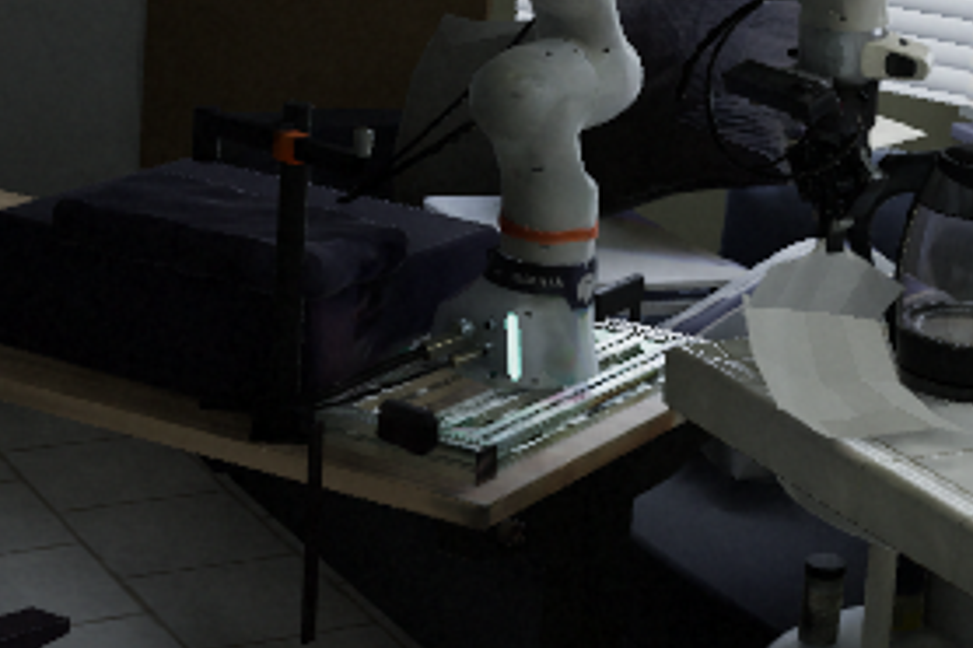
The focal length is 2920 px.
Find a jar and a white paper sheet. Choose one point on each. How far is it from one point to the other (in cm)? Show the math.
Jar: pixel (820, 590), depth ≈ 304.2 cm
White paper sheet: pixel (824, 362), depth ≈ 286.9 cm
Difference in the image plane ≈ 25.0 cm
Depth difference = 304.2 − 286.9 = 17.3 cm
Distance = √(difference in the image plane² + depth difference²) = √(25.0² + 17.3²) = 30.4 cm
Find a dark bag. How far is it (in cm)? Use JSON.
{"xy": [201, 239], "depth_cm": 324.1}
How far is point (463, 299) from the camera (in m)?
3.337
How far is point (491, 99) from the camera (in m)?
3.174
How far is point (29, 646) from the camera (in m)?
4.144
